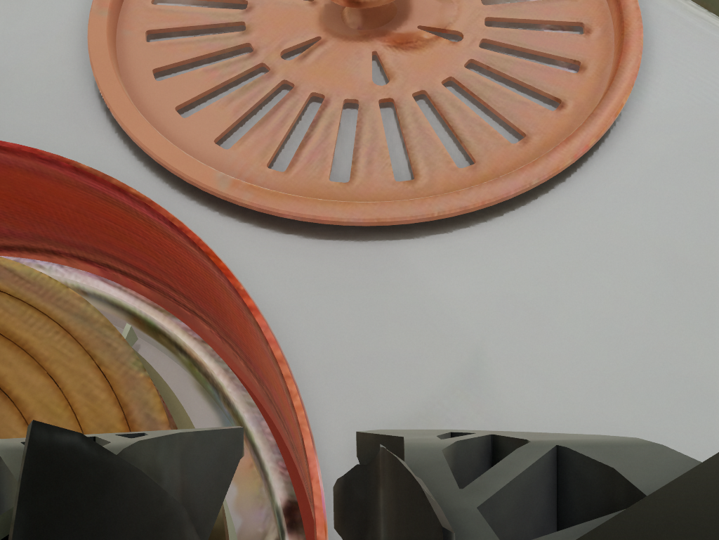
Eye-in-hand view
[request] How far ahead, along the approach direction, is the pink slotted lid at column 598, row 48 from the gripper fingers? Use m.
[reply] About 0.125 m
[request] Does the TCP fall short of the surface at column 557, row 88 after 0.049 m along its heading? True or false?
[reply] True
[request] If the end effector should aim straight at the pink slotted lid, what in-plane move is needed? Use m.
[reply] Right 0.078 m, up 0.086 m
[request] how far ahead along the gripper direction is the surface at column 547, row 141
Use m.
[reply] About 0.103 m
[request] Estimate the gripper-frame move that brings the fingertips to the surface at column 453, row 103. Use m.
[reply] Right 0.034 m, up 0.069 m, forward 0.112 m
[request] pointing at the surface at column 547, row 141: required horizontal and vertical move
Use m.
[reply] Right 0.058 m, up 0.057 m
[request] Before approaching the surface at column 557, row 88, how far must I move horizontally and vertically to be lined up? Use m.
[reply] Right 0.063 m, up 0.073 m
